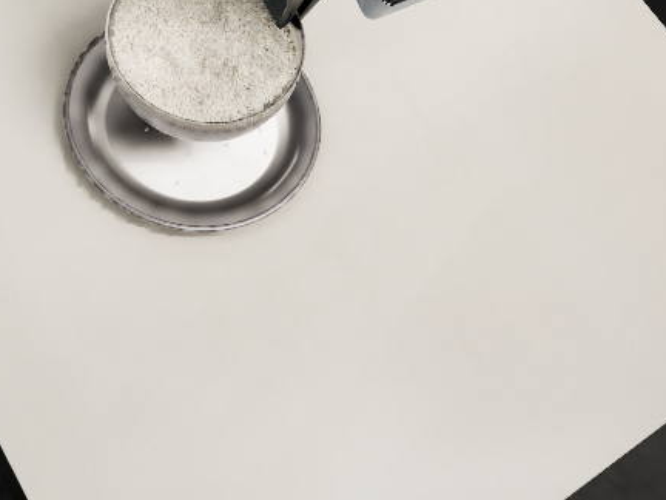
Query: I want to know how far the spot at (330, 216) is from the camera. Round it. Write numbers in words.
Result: twenty-six inches
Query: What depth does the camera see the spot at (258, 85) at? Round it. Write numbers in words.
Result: twenty-three inches
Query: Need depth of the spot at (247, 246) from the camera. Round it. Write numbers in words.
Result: twenty-five inches
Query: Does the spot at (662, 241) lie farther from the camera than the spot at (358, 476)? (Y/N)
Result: Y
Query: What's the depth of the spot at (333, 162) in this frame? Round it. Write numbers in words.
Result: twenty-seven inches
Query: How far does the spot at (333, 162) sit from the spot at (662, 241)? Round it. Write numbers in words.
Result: eleven inches
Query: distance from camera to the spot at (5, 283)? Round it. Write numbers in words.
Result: twenty-three inches
